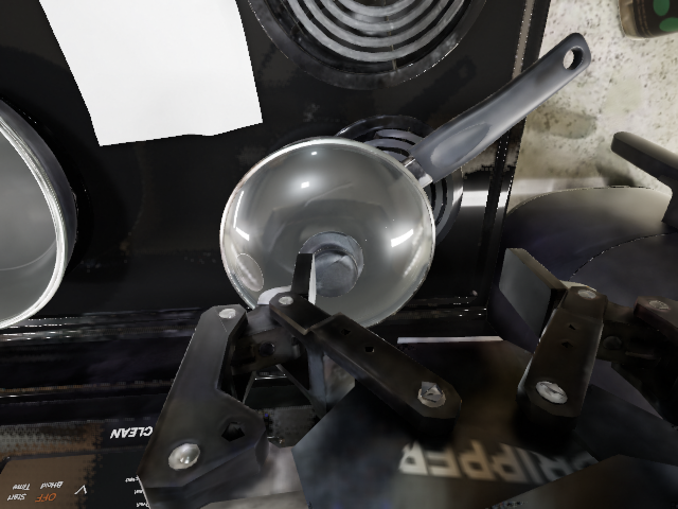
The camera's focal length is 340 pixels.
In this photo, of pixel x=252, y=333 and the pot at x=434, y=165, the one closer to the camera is pixel x=252, y=333.
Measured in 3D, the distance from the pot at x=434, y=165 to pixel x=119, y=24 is 12.1 inches.
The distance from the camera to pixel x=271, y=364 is 4.5 inches.
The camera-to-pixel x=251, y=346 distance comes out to 4.3 inches.
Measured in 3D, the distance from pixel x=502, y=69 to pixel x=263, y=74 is 9.4 inches.
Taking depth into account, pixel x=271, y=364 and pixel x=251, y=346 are 0.4 inches apart.
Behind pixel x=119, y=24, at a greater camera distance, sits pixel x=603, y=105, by 4.4 inches.
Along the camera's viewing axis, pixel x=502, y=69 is 13.6 inches out.
